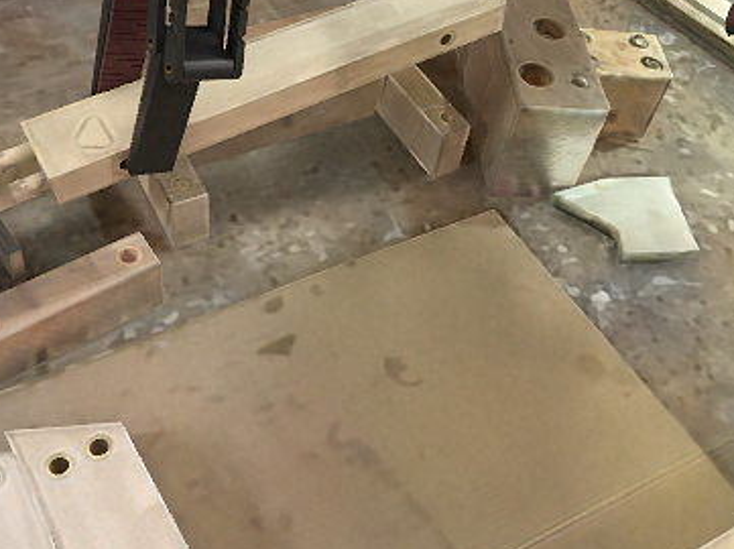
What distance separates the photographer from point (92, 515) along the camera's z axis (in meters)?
0.37

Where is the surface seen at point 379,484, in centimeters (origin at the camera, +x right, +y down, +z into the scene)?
(0.6, 10.3, 43.6)

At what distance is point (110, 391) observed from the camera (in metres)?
0.45

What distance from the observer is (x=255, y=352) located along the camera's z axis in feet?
1.55

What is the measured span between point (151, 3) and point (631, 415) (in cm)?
32.2

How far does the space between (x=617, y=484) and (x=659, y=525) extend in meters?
0.03

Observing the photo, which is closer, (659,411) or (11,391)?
(11,391)

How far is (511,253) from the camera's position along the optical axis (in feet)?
1.77

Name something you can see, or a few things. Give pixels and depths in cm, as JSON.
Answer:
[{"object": "pale wooden slat", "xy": [360, 39], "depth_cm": 48.4}]

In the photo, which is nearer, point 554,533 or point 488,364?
point 554,533

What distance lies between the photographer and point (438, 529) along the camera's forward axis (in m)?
0.43

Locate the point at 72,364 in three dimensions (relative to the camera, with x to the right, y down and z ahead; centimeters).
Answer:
(-15.0, 4.6, 45.5)

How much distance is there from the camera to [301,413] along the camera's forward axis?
45.5cm

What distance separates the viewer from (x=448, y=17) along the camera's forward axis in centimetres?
49.6

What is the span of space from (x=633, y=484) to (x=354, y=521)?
0.481ft

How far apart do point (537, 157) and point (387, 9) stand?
134 millimetres

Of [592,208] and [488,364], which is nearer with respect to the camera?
[488,364]

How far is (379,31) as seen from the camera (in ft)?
1.60
